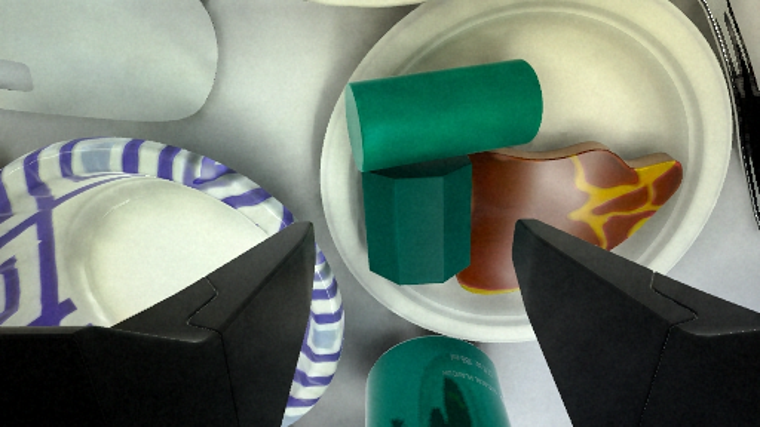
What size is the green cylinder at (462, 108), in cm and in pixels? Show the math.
Actual size ≈ 6.3 cm
Opposite edges: (347, 128), (541, 96)
Apparent size = √((541 - 347)² + (128 - 96)²) = 197 px
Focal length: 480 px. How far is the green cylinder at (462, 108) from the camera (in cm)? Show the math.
Depth = focal length × actual size / apparent size = 480 × 6.3 / 197 = 15.4 cm
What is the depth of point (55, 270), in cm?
20.7
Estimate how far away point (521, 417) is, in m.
0.262
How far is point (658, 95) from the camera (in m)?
0.174
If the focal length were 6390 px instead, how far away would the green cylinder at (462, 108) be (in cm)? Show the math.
Depth = focal length × actual size / apparent size = 6390 × 6.3 / 197 = 204.4 cm
